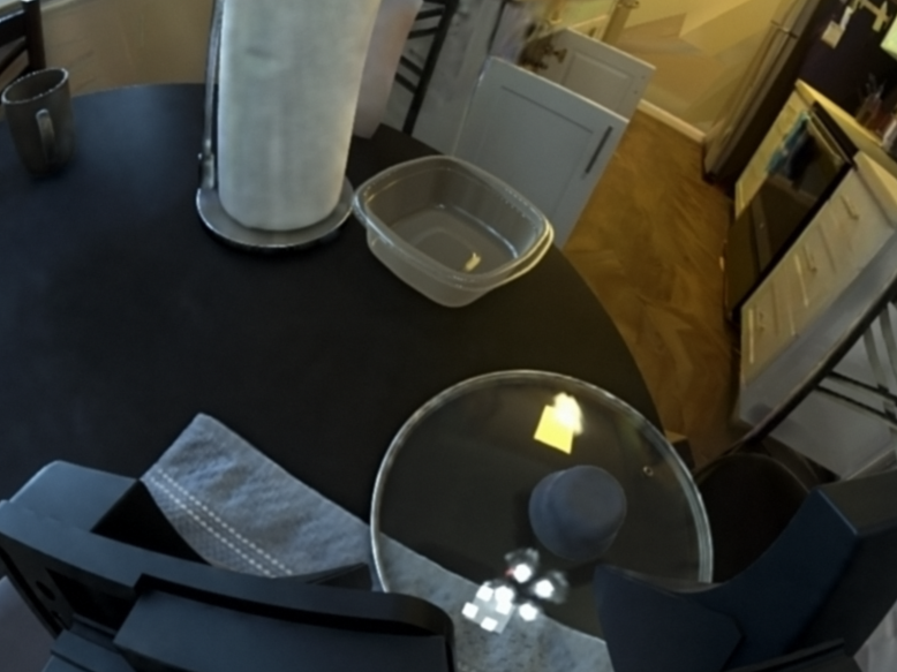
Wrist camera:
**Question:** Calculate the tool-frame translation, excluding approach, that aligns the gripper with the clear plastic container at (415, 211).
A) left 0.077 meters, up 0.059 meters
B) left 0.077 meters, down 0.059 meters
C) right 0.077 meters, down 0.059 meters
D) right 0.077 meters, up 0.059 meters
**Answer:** A

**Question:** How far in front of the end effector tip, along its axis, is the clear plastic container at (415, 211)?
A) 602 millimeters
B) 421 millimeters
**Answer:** B

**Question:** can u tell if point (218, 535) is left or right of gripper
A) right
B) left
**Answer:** B

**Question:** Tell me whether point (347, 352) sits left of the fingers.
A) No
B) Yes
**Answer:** B

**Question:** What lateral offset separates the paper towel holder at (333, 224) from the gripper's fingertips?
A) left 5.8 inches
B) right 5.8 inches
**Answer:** A

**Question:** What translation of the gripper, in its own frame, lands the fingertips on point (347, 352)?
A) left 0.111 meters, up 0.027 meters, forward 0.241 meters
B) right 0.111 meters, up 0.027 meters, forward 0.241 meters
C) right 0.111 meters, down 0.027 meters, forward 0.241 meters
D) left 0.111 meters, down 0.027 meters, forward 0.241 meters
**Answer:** D

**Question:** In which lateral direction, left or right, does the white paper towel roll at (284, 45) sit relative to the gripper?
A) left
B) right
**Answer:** A

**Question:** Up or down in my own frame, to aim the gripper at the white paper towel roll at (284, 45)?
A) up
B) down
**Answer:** A

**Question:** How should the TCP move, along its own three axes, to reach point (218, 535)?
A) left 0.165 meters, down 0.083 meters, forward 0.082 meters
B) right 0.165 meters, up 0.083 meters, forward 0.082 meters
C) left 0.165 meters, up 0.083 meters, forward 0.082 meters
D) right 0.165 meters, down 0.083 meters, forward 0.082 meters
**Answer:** A

